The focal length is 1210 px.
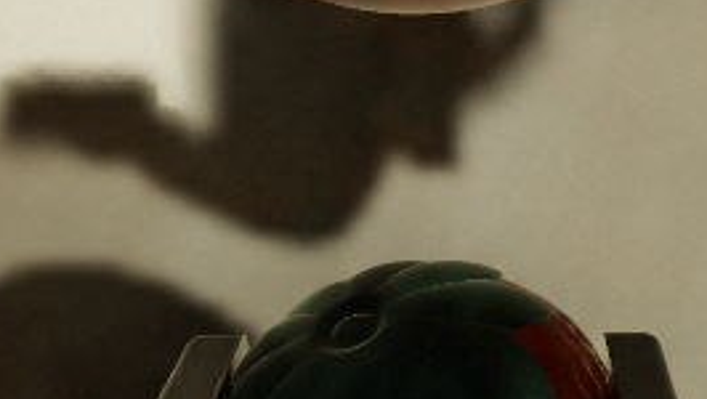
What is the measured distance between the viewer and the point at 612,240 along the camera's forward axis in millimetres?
187

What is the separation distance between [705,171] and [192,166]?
0.259 feet

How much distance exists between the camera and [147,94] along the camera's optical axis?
18.8 centimetres

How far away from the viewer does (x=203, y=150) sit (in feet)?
0.622

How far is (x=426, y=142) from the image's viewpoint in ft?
0.608

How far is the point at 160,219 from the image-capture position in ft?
0.637

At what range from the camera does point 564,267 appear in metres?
0.189

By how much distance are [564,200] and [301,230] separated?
0.136ft

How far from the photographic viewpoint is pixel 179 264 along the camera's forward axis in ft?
0.644

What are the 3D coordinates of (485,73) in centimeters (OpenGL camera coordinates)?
(2.0, 1.9, -18.1)

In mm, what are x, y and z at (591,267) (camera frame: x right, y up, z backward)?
(37, -11, -189)

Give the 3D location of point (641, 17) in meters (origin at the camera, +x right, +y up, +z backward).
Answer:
(0.042, 0.027, -0.175)

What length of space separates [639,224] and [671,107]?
0.063ft

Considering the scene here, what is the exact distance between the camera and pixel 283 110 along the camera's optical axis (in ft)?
0.611

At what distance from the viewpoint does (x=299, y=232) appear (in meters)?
0.192
